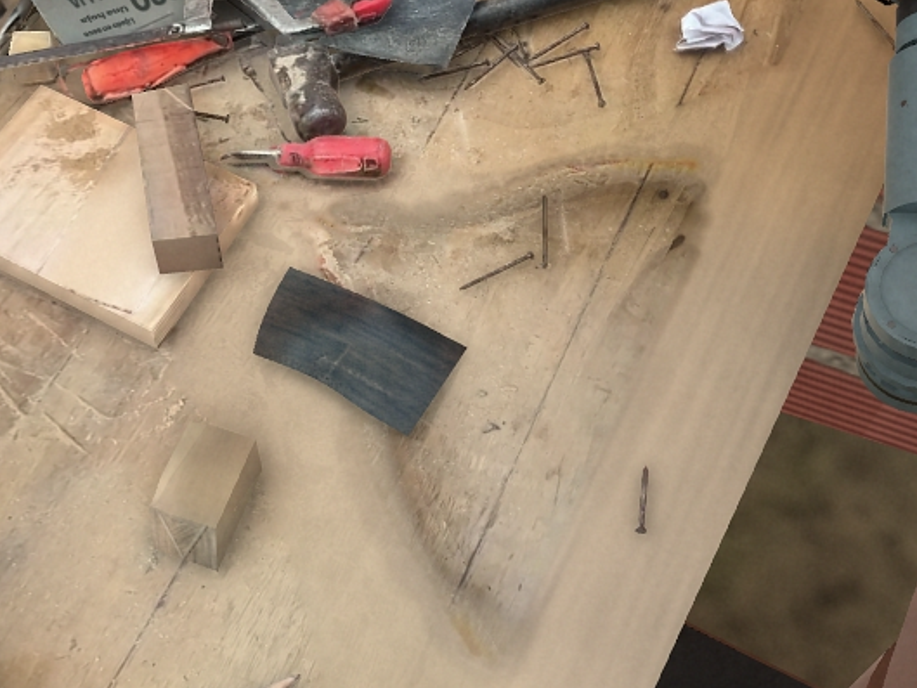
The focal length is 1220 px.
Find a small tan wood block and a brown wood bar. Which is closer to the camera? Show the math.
Small tan wood block: at (193, 519), depth ≈ 60.5 cm
Brown wood bar: at (162, 172), depth ≈ 71.1 cm
Compare the depths: 60.5 < 71.1
Closer: small tan wood block
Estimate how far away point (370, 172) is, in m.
0.75
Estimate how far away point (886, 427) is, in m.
1.42
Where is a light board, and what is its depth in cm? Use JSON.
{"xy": [40, 191], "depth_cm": 75.3}
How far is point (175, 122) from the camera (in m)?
0.73
